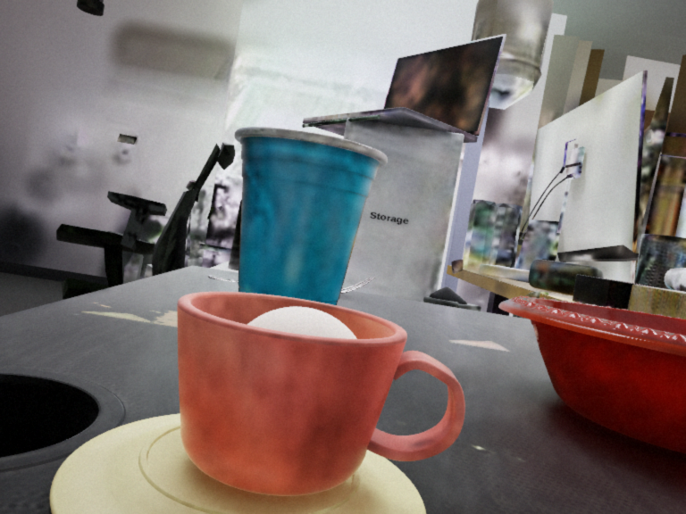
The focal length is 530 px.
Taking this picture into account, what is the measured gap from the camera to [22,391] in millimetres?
199

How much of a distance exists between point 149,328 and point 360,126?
38.30 inches

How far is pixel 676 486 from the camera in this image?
194 mm

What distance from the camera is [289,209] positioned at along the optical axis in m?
0.304

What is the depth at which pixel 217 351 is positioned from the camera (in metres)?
0.115

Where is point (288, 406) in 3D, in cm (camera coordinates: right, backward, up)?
(-1.2, -11.3, -3.2)

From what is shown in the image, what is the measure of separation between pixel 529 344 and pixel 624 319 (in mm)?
146

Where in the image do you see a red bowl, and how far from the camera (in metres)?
(623, 377), 0.230 metres

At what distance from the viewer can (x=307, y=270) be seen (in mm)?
311

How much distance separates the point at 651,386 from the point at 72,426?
0.757ft

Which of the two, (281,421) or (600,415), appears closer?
(281,421)

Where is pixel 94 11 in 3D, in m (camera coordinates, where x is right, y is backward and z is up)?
(-0.329, -0.701, 0.325)

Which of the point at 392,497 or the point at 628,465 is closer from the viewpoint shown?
the point at 392,497

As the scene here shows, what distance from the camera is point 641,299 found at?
692mm

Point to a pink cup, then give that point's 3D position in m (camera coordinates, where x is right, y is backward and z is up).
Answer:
[329, 388], at (-0.003, -0.115, -0.028)

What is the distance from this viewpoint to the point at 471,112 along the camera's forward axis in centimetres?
127.1

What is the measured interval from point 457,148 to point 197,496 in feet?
3.721

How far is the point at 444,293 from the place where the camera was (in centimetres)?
109.7

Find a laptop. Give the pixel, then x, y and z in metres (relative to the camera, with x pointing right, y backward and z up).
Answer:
[423,100], at (0.214, -1.404, 0.415)

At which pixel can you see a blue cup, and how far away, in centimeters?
(298,203), 30.4 centimeters

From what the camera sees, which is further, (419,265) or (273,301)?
(419,265)
